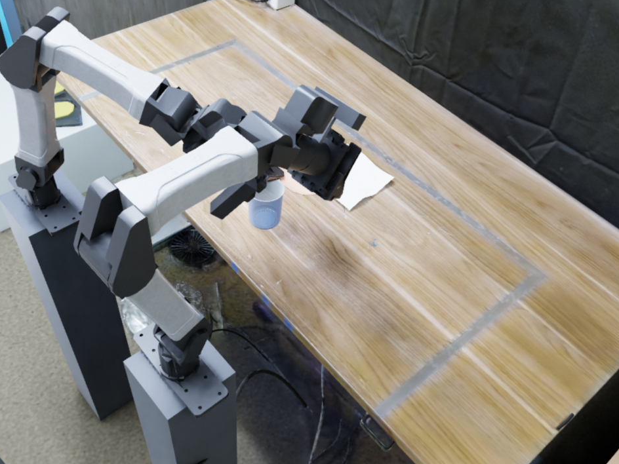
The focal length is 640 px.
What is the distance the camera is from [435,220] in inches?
55.01

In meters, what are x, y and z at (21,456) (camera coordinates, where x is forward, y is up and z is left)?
(1.849, -0.650, 0.834)

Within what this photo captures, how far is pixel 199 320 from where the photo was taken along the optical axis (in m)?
1.00

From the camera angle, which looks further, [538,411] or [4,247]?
[4,247]

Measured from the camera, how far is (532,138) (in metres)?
1.51

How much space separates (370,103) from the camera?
5.409 feet

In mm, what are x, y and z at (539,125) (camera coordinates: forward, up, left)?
(1484, 248, -536)

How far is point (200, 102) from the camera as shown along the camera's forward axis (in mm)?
1598

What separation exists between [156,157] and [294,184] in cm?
42.3

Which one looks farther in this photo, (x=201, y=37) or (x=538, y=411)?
(x=201, y=37)

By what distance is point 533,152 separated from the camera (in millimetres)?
1526

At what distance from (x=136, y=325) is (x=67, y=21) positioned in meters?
1.27

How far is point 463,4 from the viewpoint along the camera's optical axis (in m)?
1.46

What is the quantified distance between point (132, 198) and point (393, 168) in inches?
33.30

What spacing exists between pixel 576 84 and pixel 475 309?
540 mm

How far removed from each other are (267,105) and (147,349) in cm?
73.9

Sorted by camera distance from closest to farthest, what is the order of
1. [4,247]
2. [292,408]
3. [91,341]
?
[91,341], [292,408], [4,247]

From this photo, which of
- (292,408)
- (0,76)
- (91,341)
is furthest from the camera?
(0,76)

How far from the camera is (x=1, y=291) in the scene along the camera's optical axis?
2207mm

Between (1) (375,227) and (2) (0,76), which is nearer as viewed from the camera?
(1) (375,227)

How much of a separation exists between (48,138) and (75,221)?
197 mm

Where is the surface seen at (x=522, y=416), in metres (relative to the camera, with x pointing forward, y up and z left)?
(1.109, -0.321, -0.371)

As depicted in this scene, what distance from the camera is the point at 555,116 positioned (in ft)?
4.73
